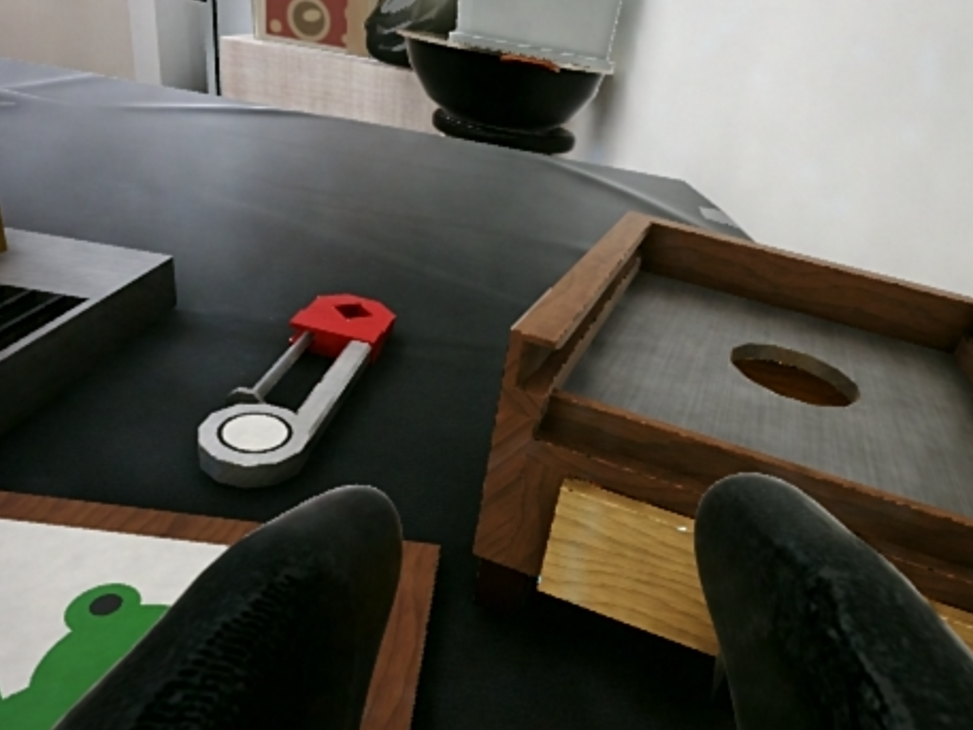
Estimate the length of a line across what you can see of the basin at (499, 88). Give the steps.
Physical size ≈ 33.7 cm
Edges: (411, 67), (585, 105)
Size in the image = sqrt((585 - 411)^2 + (105 - 67)^2) = 178 px
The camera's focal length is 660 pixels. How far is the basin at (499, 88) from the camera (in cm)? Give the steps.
Depth = focal length * physical size / size in the image = 660 * 33.7 / 178 = 125.0 cm
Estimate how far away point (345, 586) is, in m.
0.06
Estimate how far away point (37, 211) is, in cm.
39.2
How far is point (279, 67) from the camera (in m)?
1.58
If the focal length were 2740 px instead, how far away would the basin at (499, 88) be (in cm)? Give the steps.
Depth = focal length * physical size / size in the image = 2740 * 33.7 / 178 = 518.8 cm
